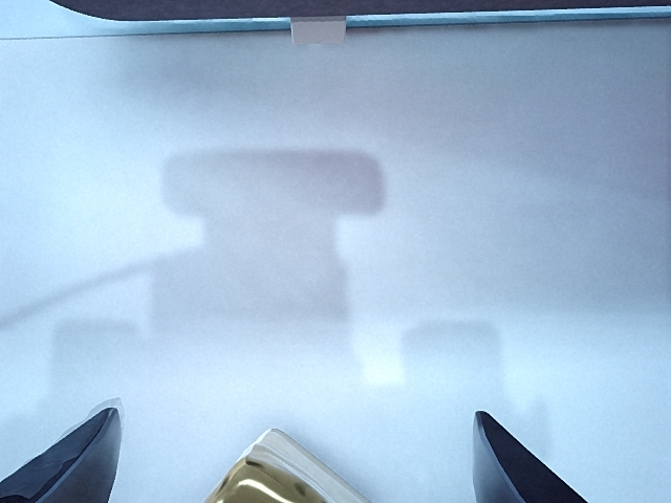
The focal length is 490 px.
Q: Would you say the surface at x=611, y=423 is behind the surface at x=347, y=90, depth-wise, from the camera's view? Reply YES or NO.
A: NO
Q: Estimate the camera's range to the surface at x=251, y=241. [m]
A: 0.183
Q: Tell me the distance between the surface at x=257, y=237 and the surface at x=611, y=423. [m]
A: 0.143
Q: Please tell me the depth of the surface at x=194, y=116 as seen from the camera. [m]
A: 0.194
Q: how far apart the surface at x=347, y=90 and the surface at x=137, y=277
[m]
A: 0.110
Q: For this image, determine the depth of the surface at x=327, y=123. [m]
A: 0.195
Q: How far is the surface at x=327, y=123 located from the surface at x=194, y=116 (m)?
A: 0.053
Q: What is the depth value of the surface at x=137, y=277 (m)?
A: 0.179
